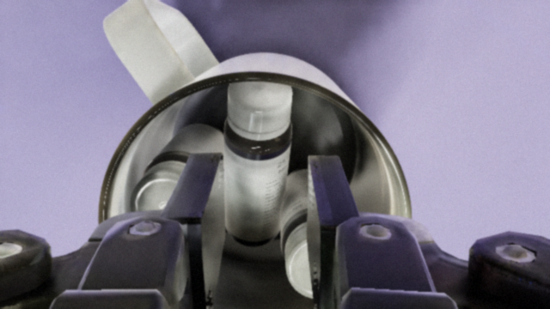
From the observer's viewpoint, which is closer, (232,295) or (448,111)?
(232,295)

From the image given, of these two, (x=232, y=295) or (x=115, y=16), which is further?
(x=232, y=295)

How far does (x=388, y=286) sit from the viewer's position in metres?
0.065

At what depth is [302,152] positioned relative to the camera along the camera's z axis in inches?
9.20

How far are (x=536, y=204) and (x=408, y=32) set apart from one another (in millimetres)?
100

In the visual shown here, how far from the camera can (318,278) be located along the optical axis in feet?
0.306

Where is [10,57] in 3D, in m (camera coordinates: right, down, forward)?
(-0.114, -0.042, 0.232)

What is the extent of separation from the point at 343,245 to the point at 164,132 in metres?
0.141

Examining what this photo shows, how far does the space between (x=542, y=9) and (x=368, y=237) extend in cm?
19.2

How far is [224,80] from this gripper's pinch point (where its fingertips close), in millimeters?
31

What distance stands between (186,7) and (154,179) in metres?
0.100

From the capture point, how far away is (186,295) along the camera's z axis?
0.292 feet

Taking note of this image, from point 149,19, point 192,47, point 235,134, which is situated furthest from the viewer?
point 192,47

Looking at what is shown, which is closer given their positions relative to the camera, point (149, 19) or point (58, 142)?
point (149, 19)

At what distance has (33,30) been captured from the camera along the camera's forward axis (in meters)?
0.230

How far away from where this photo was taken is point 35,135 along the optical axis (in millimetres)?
240

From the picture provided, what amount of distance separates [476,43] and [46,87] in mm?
187

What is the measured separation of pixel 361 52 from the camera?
0.757 feet

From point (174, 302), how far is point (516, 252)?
46mm

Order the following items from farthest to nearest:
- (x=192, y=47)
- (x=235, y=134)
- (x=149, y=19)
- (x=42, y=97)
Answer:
(x=42, y=97)
(x=192, y=47)
(x=235, y=134)
(x=149, y=19)

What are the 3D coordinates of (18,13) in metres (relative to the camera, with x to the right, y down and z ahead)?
(-0.109, -0.060, 0.228)

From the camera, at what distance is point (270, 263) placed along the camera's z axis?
0.705 feet

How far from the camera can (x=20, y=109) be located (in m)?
0.238

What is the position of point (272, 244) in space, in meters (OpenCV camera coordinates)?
(-0.001, 0.039, 0.234)

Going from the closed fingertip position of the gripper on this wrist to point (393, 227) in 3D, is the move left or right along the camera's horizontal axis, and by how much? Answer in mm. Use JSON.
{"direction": "right", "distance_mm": 20}

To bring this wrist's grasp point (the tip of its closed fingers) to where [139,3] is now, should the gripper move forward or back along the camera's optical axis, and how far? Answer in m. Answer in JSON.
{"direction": "forward", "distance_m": 0.025}

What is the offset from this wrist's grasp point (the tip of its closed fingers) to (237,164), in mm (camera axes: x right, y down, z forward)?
(-11, -6, 62)
